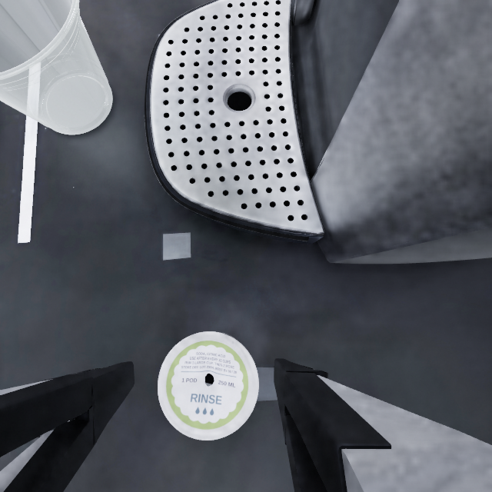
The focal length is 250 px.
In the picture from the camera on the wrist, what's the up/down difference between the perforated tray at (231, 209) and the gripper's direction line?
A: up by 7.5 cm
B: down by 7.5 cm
A
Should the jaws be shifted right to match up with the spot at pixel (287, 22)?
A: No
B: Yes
B
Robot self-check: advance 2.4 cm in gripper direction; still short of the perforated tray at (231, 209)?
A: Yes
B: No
A
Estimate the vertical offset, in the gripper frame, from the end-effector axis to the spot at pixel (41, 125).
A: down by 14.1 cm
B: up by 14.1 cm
B
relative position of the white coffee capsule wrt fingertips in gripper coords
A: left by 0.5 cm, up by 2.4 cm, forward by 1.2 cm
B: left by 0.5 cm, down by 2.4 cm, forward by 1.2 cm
B
